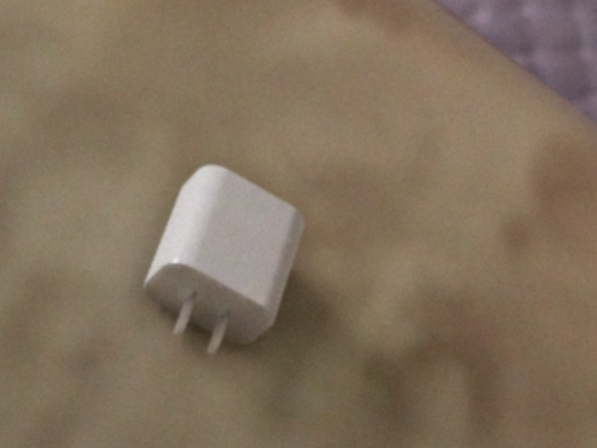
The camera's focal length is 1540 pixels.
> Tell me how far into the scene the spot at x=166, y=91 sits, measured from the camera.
around 559 millimeters
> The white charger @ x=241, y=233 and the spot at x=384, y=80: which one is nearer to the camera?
the white charger @ x=241, y=233
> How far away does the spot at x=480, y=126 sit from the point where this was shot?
around 630 millimeters
